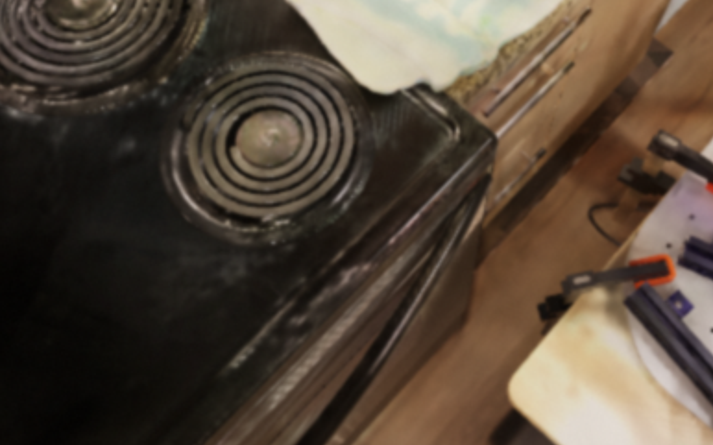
Q: The cupboard drawer at pixel (519, 161) is how far from the camera? [millimeters] Number only.
A: 1338
Q: Pixel (436, 85) is how far from the camera? [millimeters] Number only.
A: 705
Q: Pixel (364, 408) is how far from the camera? [millimeters] Number only.
A: 1242
Q: Pixel (604, 21) is how far from the camera? [millimeters] Number only.
A: 1106
